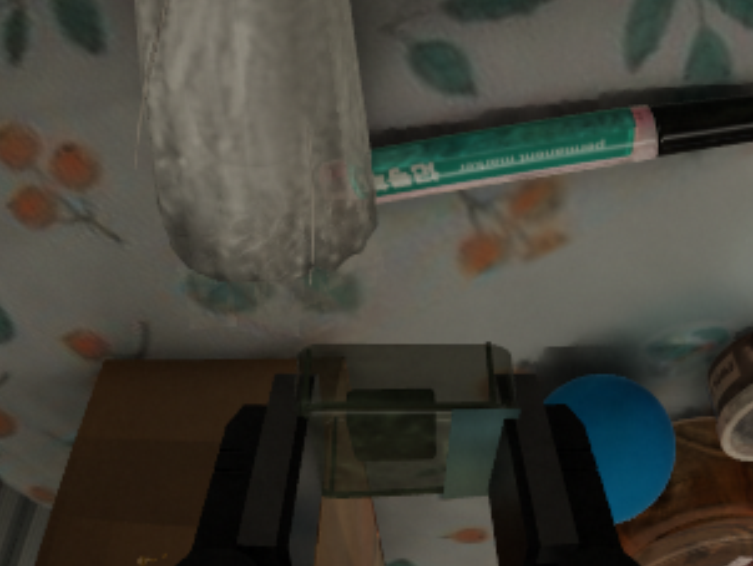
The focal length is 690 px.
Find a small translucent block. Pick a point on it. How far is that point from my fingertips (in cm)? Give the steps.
Where the fingertips would meet: pixel (404, 440), depth ≈ 11.2 cm
Small translucent block: pixel (350, 397), depth ≈ 9.9 cm
Ahead = object depth - fingertip depth = 9.9 - 11.2 = -1.3 cm
Right of the fingertips ≈ -0.8 cm
Down from the fingertips ≈ -0.9 cm
Distance = √(ahead² + right² + down²) = √((-1.3)² + (-0.8)² + (-0.9)²) = 1.8 cm
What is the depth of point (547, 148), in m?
0.193
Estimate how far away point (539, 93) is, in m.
0.199
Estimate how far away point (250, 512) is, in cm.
8.4
